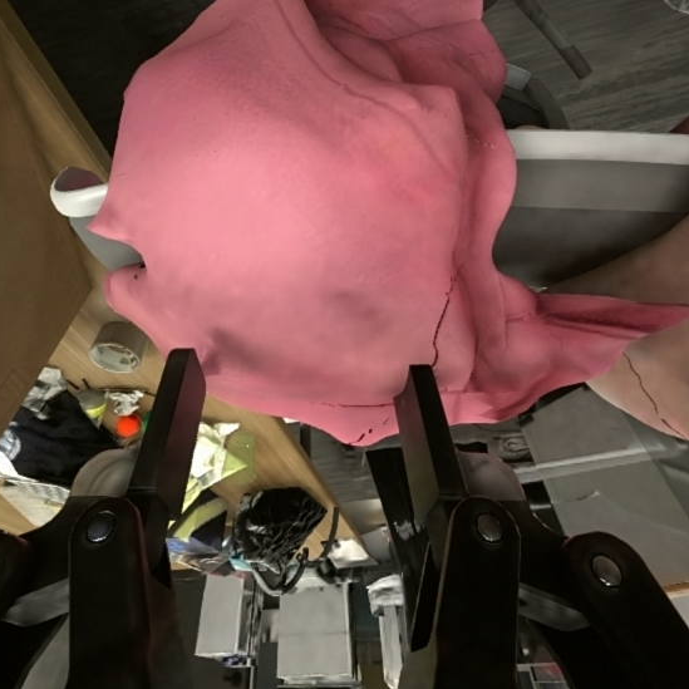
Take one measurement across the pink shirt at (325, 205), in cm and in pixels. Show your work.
Actual size ≈ 14.9 cm
Edges: (130, 320), (495, 107)
Size in the image = sqrt((495 - 130)^2 + (320 - 107)^2) = 423 px
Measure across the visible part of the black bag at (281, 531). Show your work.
Actual size ≈ 28.3 cm
Edges: (256, 579), (304, 489)
Size in the image = sqrt((304 - 256)^2 + (579 - 489)^2) = 102 px
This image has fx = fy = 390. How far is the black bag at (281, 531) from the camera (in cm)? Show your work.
Distance from the camera = focal length * actual size / size in the image = 390 * 28.3 / 102 = 108.2 cm
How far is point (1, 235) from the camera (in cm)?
40.9
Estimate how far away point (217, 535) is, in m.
1.133
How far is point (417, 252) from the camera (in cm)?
10.2
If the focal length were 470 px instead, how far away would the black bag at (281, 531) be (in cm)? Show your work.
Distance from the camera = focal length * actual size / size in the image = 470 * 28.3 / 102 = 130.4 cm
